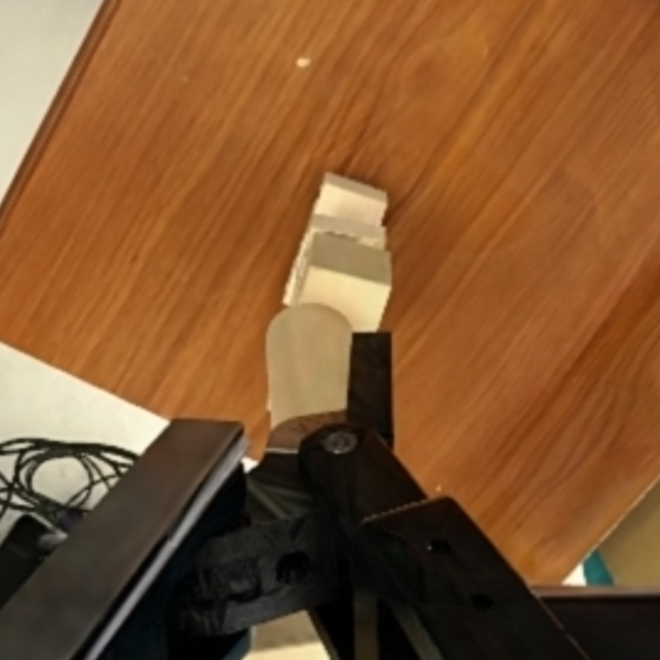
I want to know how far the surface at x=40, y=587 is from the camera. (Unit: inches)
3.6 in
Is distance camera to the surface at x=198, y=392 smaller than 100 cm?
Yep
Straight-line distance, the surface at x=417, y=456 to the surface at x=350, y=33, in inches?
8.4 in
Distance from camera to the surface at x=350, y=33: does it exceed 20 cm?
Yep
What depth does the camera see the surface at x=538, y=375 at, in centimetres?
41.4 cm
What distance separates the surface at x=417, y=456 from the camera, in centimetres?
44.2 cm
